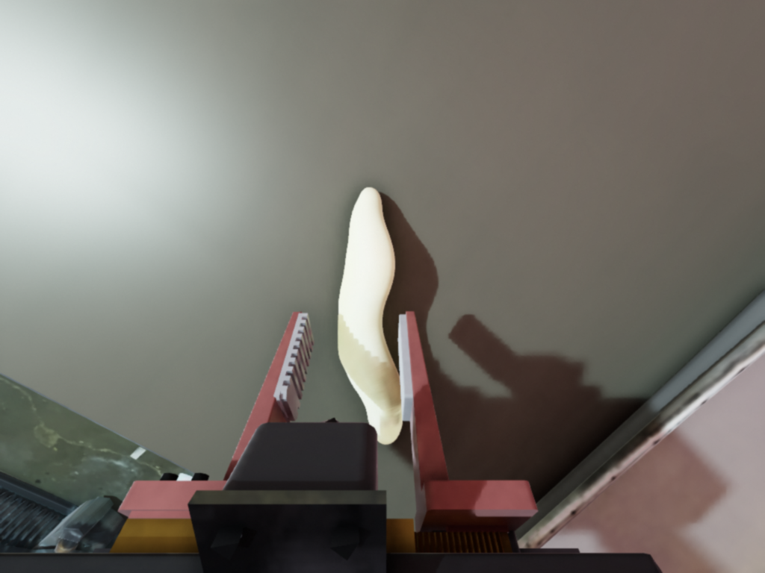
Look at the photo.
**Question:** side-to-side offset of the point at (69, 171) from fingertips
Give it in mm. Format: JSON Count right as positive.
**Answer:** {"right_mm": -147}

**Question:** How far must you still advance to be level with the point at (69, 171) (mm)? Format: JSON
**Answer:** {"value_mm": 59}

**Question:** Is the gripper to the left of the point at (124, 278) in the image? Format: JSON
**Answer:** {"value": false}

**Question:** How much distance separates the camera from the point at (124, 278) (mm)? Format: JSON
**Answer:** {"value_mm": 163}

**Question:** to reach the point at (436, 394) do the jaws go right? Format: JSON
**Answer:** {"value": true}

